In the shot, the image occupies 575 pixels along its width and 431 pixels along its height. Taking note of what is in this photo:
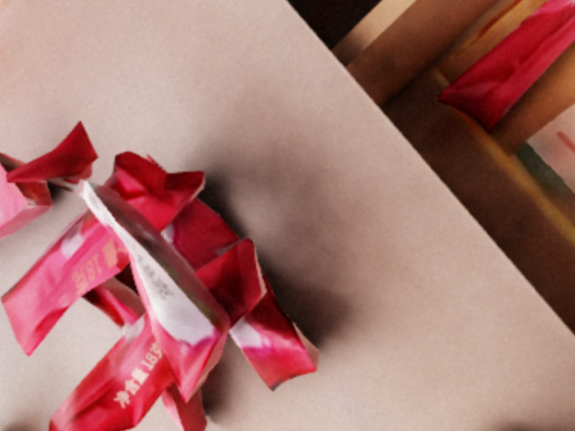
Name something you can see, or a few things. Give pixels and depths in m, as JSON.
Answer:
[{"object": "red snack packet", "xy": [537, 52], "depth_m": 0.359}]

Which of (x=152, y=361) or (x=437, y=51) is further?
(x=437, y=51)

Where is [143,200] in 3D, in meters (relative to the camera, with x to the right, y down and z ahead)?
(-0.087, -0.009, 0.288)

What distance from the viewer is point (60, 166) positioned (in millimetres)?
278

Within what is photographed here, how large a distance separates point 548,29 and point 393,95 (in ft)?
0.402

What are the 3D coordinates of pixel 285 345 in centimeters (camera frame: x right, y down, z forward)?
(-0.1, 7.5, 27.4)

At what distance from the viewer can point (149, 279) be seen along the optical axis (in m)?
0.243

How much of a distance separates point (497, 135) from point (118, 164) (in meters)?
0.289

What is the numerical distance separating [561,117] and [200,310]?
1.014 feet

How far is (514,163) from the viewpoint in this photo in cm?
38.6

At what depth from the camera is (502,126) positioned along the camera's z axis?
1.286 ft

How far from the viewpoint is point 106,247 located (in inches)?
11.81

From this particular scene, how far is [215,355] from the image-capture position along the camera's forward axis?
0.243 meters

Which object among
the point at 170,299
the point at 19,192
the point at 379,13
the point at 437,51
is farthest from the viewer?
the point at 437,51

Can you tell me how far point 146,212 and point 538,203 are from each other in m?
0.291

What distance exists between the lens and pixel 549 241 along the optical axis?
14.60 inches

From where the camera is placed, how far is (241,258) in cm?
27.6

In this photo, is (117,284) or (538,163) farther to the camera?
(538,163)
